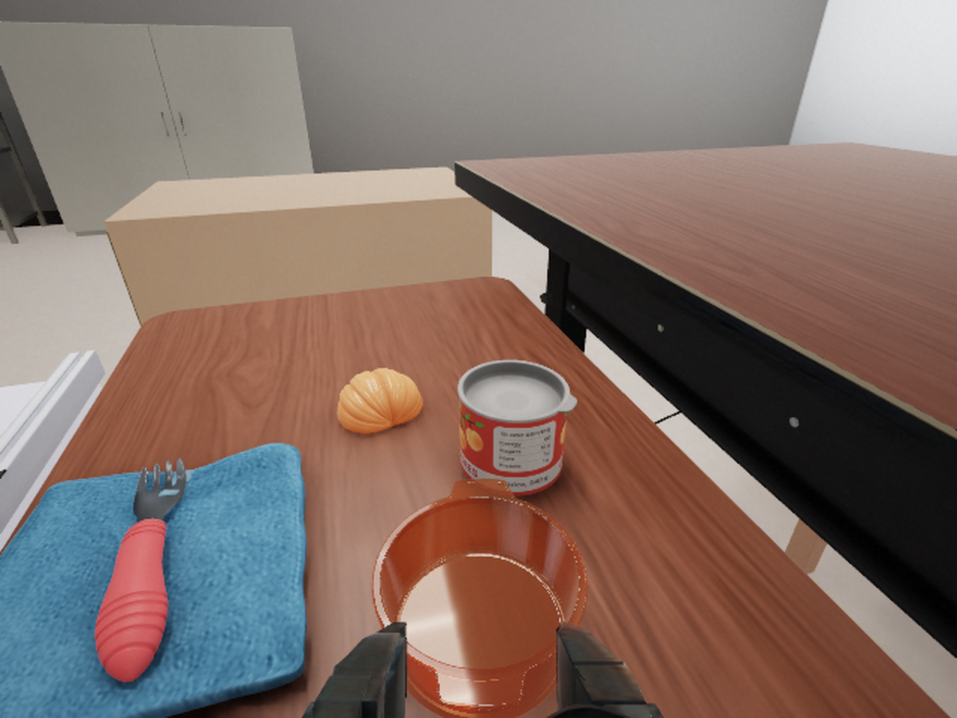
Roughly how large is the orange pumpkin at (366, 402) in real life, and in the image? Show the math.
True span ≈ 5.7 cm
Edge pixels: (338, 413), (415, 386)
Span in the image = sqrt((415 - 338)^2 + (413 - 386)^2) = 82 px
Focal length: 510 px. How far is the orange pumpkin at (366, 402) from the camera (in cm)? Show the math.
Depth = focal length * true span / span in the image = 510 * 5.7 / 82 = 35.5 cm
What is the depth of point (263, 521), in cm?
26.4
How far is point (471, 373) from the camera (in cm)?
31.0
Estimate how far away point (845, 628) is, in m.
0.225
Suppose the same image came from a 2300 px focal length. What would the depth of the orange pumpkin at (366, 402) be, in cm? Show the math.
Depth = focal length * true span / span in the image = 2300 * 5.7 / 82 = 159.9 cm
